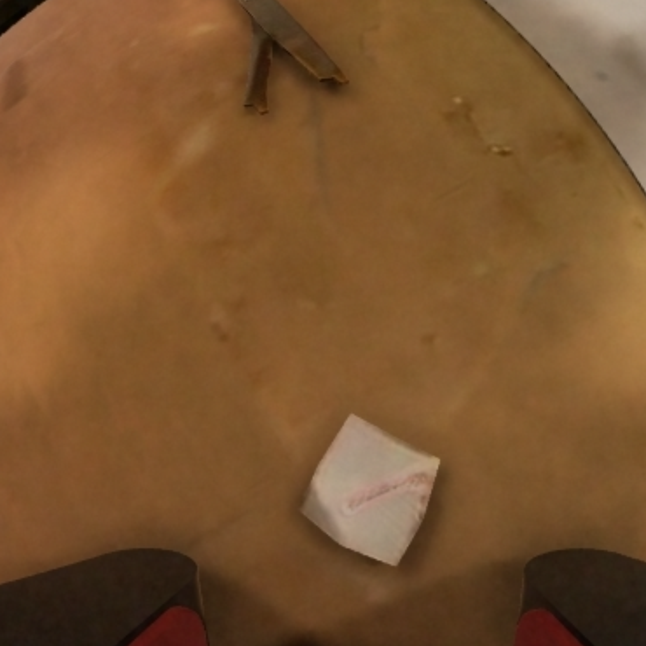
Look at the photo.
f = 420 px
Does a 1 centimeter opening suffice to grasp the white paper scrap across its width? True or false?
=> False.
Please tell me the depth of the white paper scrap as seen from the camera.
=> Roughly 8.5 centimeters.
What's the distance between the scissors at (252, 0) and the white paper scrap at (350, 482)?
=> Roughly 14.1 centimeters.
